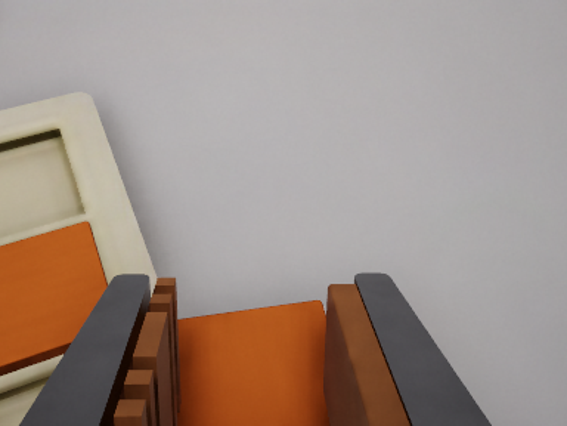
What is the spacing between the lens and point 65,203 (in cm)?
12.9

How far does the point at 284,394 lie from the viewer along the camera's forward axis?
76mm

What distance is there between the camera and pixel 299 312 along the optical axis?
0.279 ft

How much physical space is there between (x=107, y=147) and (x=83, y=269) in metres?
0.032

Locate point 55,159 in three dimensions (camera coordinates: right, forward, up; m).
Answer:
(-0.050, 0.136, 0.012)

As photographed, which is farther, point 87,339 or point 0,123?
point 0,123

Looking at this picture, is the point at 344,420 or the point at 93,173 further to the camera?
the point at 93,173

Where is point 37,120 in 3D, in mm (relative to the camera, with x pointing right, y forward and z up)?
(-55, 139, 21)

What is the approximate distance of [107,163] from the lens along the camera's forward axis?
0.434 feet

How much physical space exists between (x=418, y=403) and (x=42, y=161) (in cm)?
11.0

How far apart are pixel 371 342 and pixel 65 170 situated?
0.316 feet

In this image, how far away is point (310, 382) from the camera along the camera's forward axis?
0.255 ft

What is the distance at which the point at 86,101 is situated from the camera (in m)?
0.143

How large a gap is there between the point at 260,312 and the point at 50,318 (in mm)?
45

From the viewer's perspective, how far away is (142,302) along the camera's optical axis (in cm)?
6.4

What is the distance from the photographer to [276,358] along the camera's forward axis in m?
0.080

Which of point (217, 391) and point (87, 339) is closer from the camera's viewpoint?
point (87, 339)

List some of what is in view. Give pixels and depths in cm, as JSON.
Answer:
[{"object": "orange square tile", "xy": [45, 274], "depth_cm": 11.4}]
